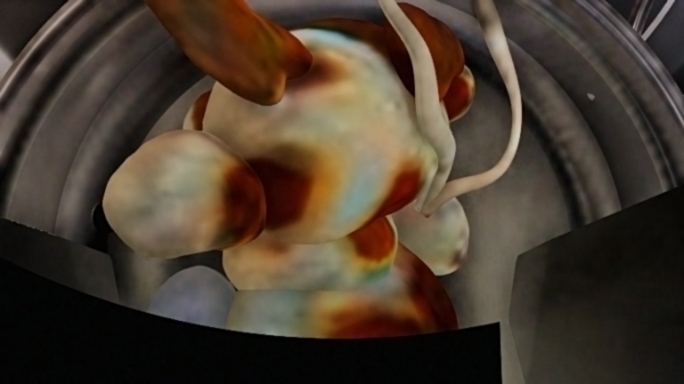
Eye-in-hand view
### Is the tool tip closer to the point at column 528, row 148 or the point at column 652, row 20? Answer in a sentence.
The point at column 528, row 148 is closer.

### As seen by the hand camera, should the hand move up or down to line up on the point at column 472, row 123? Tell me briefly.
Up from the camera's view.

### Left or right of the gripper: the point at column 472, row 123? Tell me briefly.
My answer: right.

